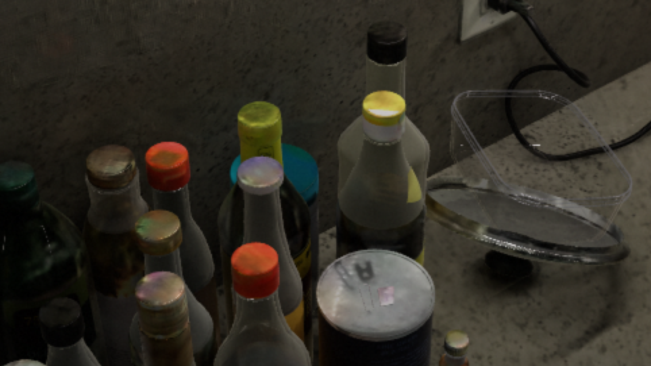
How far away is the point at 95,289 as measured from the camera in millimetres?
974

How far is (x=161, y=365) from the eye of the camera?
29.51 inches

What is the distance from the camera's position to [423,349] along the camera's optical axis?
0.932 m

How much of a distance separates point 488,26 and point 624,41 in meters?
0.231

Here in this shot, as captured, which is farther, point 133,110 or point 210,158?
point 210,158

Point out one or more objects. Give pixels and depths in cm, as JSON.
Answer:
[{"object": "bottle", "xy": [384, 218], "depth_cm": 94.5}, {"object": "clear container", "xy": [540, 165], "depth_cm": 120.7}, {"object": "black cable", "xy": [584, 84], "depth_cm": 112.0}, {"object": "dark salt canister", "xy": [380, 295], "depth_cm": 92.6}]

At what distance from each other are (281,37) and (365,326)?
245 mm

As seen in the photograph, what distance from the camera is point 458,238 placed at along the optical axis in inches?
45.95

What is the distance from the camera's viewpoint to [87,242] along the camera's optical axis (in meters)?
0.958

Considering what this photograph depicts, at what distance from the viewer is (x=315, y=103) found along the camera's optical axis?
3.510ft

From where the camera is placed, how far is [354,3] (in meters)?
1.033

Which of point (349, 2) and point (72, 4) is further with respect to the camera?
point (349, 2)

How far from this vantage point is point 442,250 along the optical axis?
1.156 meters

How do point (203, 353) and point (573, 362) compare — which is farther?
point (573, 362)

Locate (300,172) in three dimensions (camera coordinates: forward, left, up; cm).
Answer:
(100.9, 2.0, 0.9)

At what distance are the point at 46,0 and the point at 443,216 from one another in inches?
15.15

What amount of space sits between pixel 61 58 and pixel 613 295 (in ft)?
1.719

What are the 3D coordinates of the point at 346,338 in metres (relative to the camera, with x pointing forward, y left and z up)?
(0.906, -0.015, -0.110)
